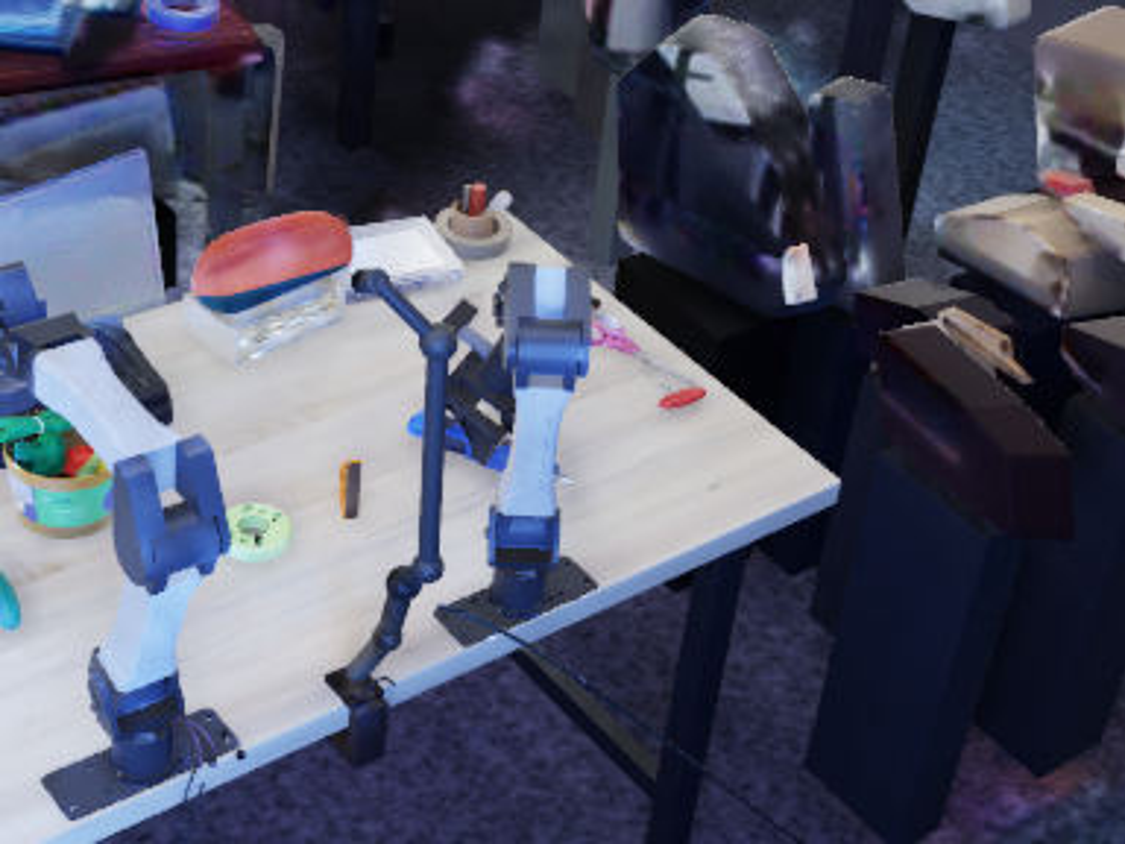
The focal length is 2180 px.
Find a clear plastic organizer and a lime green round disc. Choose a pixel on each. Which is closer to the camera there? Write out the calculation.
Clear plastic organizer: at (329, 309), depth ≈ 297.2 cm
Lime green round disc: at (273, 543), depth ≈ 258.5 cm
Comparison: 258.5 < 297.2
Answer: lime green round disc
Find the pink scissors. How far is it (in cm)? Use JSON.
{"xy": [607, 320], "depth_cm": 307.4}
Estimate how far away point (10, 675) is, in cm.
237.9
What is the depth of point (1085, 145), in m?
3.965
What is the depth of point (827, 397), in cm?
378.4
